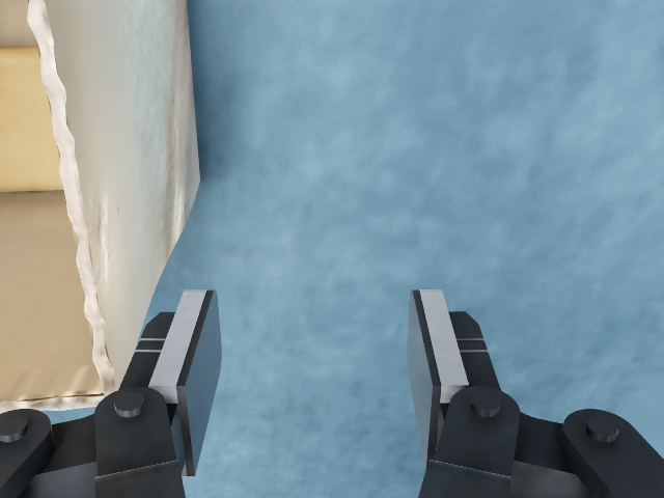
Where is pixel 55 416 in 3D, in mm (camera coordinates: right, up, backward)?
(-156, -94, -424)

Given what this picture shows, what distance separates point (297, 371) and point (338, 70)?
0.544 feet

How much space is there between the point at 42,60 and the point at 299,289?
228 mm

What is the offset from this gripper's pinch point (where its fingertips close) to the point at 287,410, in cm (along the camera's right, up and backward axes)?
(-2.0, -7.1, -25.1)

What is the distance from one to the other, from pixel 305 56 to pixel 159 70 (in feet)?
0.257

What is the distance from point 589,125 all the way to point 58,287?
238 mm

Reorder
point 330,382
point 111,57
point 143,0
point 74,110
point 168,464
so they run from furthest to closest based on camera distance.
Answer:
1. point 330,382
2. point 143,0
3. point 111,57
4. point 74,110
5. point 168,464

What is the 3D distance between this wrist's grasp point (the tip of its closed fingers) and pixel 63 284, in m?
0.142

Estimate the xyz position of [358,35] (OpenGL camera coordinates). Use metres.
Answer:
(0.011, 0.092, -0.325)

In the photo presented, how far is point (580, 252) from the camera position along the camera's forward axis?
1.224 ft

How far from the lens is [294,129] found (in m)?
0.345

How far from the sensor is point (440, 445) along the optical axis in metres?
0.122

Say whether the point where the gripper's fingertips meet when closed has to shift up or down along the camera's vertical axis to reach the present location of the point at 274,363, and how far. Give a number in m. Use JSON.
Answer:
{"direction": "down", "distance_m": 0.042}

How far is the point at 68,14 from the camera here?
0.181 m

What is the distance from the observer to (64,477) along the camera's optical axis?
4.91 inches

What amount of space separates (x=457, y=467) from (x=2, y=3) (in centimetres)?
29.0

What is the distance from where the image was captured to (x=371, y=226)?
36.7 centimetres

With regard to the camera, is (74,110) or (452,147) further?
(452,147)

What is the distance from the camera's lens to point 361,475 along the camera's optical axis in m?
0.443

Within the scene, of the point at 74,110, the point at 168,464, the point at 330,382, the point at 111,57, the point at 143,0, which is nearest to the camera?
the point at 168,464

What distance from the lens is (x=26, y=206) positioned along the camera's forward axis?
0.341m

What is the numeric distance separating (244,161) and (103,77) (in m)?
0.145

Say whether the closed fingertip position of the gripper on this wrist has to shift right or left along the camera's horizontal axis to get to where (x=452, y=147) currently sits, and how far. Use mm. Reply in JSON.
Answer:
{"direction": "right", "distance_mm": 60}

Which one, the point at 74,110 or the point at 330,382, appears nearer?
the point at 74,110

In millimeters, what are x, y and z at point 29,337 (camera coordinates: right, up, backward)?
(-99, -29, -248)

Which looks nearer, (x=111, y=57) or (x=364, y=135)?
(x=111, y=57)

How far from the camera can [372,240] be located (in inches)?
14.60
